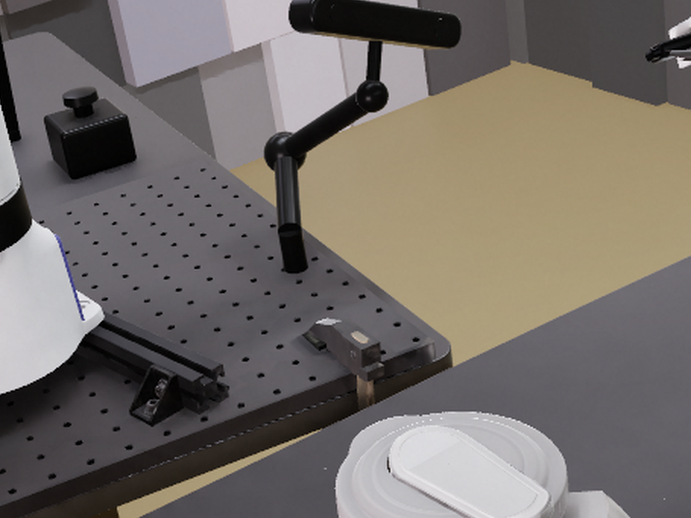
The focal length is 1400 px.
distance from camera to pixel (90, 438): 1.025 m
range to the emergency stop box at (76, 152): 1.520 m
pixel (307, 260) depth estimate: 1.241 m
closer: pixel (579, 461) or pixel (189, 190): pixel (579, 461)
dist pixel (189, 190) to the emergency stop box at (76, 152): 0.176 m
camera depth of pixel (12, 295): 1.030 m
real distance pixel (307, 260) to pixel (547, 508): 0.745 m
